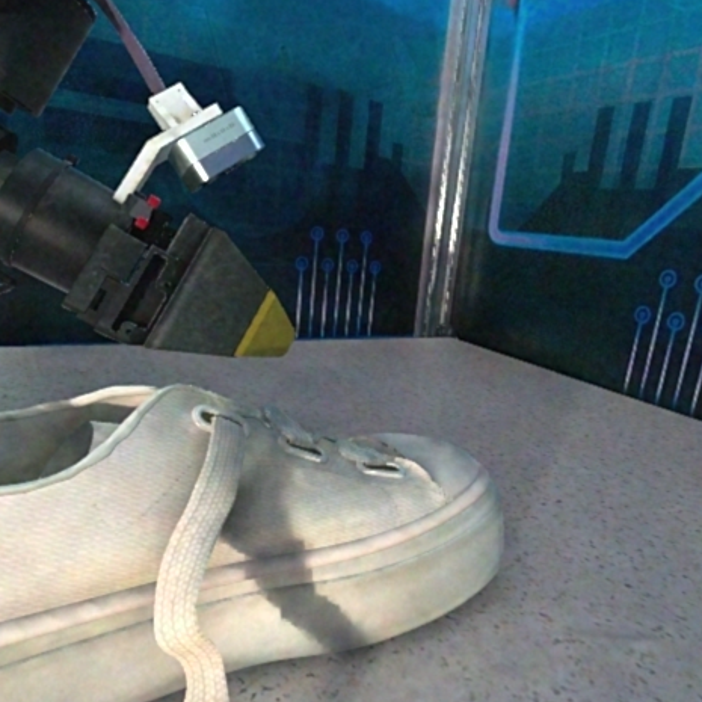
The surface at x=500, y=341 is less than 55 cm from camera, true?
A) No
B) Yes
A
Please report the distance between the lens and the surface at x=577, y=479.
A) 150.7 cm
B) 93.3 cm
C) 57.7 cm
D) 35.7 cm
D
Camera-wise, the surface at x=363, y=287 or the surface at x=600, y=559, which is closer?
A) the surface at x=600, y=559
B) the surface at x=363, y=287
A
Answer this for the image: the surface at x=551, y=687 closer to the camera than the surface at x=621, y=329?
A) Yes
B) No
A
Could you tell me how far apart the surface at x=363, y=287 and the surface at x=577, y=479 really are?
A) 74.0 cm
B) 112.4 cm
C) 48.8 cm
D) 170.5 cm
C
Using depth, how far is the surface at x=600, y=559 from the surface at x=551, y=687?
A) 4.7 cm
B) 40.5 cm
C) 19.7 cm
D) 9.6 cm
D
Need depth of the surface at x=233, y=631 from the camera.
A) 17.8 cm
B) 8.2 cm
A
